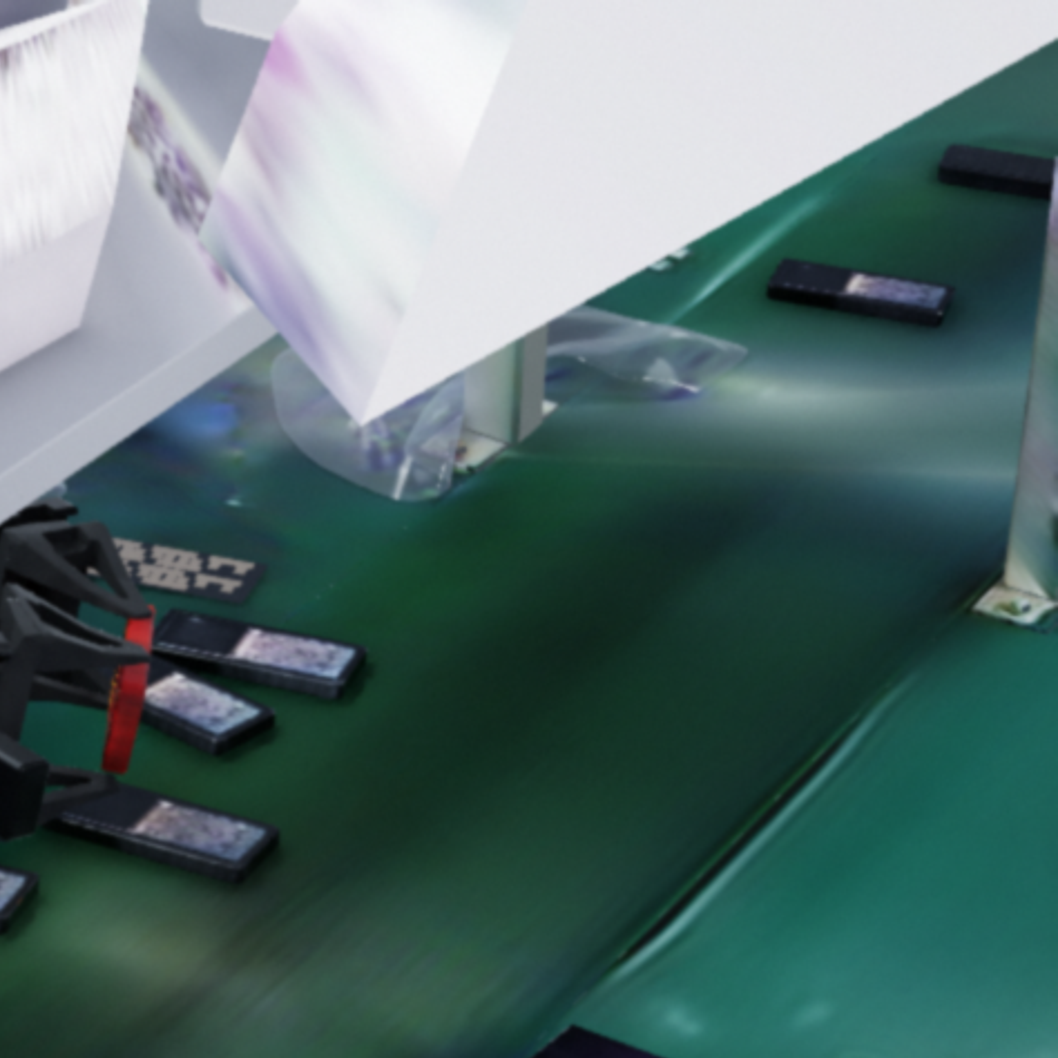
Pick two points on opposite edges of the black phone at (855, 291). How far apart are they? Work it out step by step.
True span: about 12.8 cm
Edge pixels: (770, 277), (950, 307)
Span in pixels = sqrt((950 - 770)^2 + (307 - 277)^2) = 182 px
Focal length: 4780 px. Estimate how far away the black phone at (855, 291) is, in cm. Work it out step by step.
Distance = focal length * true span / span in pixels = 4780 * 12.8 / 182 = 336.2 cm
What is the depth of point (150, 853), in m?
2.620
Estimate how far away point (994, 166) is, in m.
3.553
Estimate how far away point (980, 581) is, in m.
2.976
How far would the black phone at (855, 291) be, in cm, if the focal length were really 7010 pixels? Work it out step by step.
Distance = focal length * true span / span in pixels = 7010 * 12.8 / 182 = 493.0 cm
